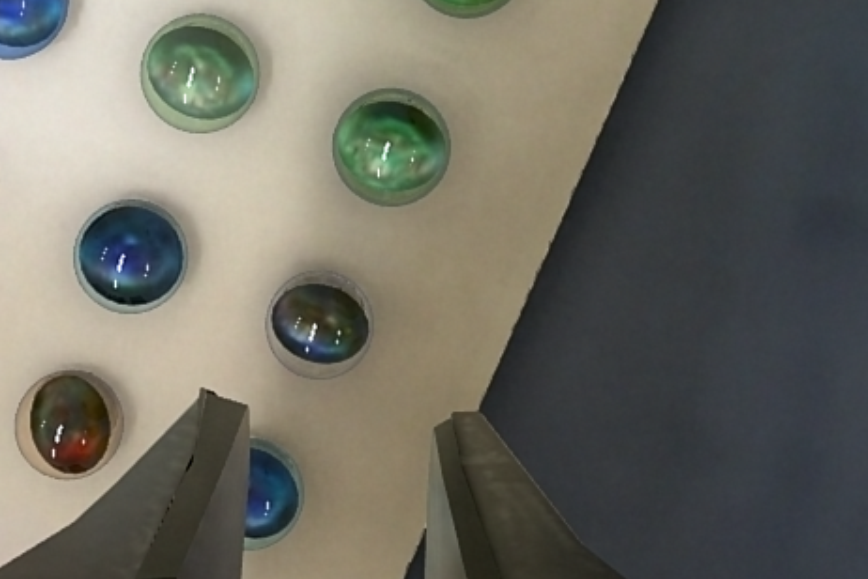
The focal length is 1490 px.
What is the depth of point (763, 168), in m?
0.189
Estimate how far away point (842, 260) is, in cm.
19.1
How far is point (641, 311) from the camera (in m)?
0.194
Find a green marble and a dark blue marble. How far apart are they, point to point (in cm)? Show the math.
Green marble: at (198, 66), depth ≈ 17.0 cm
Dark blue marble: at (141, 250), depth ≈ 17.6 cm
Difference across the image ≈ 2.3 cm
Depth difference = 17.6 - 17.0 = 0.6 cm
Distance = sqrt(difference across the image^2 + depth difference^2) = sqrt(2.3^2 + 0.6^2) = 2.4 cm
